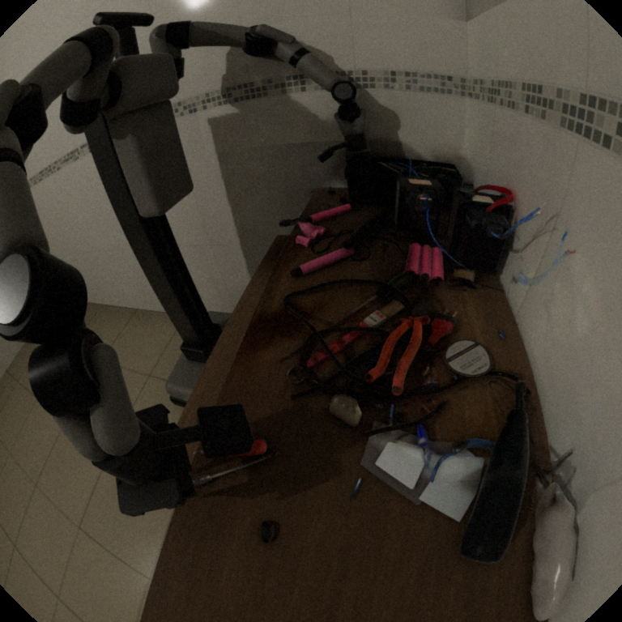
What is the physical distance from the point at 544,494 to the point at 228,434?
354mm

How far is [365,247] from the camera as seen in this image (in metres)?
0.587

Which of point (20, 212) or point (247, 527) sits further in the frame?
point (247, 527)

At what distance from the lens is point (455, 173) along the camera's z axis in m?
0.665

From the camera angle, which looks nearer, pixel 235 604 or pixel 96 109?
pixel 235 604

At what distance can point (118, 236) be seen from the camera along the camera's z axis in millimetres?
1263

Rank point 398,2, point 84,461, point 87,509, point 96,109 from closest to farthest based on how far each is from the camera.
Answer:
point 96,109
point 398,2
point 87,509
point 84,461

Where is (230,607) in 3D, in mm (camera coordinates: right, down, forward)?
(-85, 312, 174)

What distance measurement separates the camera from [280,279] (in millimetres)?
543

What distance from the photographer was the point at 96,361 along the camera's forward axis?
0.150 m

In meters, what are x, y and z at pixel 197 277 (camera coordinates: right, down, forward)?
(-0.576, -0.170, 1.360)

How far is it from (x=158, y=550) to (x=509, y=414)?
121.8 cm

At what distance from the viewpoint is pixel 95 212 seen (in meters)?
1.169

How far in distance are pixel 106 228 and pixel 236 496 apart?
1565mm

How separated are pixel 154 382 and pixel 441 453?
1.397m

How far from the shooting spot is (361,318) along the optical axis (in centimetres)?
44.9

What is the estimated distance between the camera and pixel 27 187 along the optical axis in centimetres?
14.3
